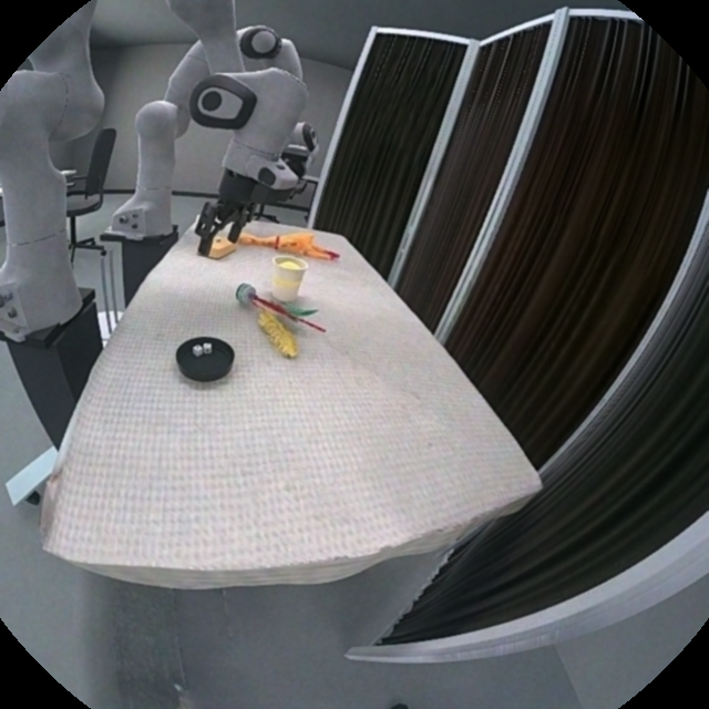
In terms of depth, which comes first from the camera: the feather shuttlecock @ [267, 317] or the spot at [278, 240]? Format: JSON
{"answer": "feather shuttlecock @ [267, 317]"}
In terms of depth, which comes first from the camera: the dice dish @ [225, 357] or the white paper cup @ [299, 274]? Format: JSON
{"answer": "dice dish"}
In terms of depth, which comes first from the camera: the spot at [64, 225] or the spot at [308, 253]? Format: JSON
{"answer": "spot at [64, 225]"}
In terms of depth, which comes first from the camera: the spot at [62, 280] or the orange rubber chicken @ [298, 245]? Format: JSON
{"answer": "spot at [62, 280]"}
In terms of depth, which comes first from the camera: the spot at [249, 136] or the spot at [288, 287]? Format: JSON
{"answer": "spot at [249, 136]"}
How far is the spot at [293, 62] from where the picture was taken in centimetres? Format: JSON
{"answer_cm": 58.0}
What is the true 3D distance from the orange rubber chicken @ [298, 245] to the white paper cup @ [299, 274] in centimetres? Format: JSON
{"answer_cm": 33.0}
